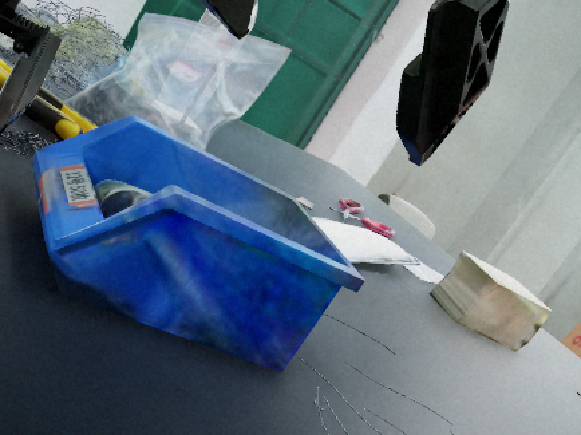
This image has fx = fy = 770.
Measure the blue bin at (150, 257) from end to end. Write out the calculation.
Real size ≈ 19.6 cm
Opposite edges: (32, 170), (319, 317)
Size in the image = sqrt((319 - 32)^2 + (317 - 170)^2) = 322 px
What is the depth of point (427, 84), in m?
0.208
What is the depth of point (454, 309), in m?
0.935
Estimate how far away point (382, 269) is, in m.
0.951
